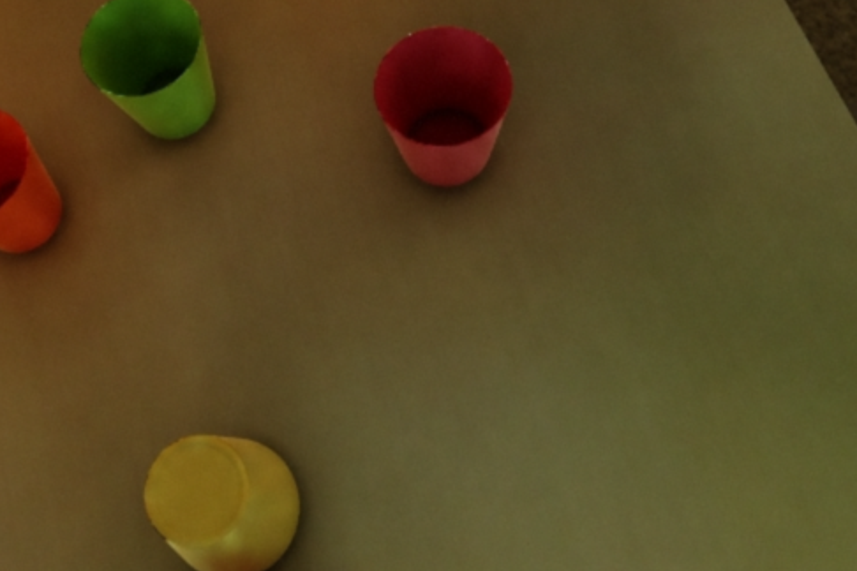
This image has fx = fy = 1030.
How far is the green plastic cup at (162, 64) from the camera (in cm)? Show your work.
Real size ≈ 9.8 cm
Edge pixels: (103, 5), (211, 113)
Size in the image = √((211 - 103)² + (113 - 5)²) = 153 px
Depth = focal length × real size / size in the image = 1030 × 9.8 / 153 = 66.0 cm
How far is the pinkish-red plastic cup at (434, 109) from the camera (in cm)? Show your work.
Real size ≈ 9.1 cm
Edge pixels: (411, 170), (465, 28)
Size in the image = √((465 - 411)² + (170 - 28)²) = 152 px
Depth = focal length × real size / size in the image = 1030 × 9.1 / 152 = 61.7 cm
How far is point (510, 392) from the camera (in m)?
0.575
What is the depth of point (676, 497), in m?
0.539
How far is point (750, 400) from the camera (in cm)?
55.2
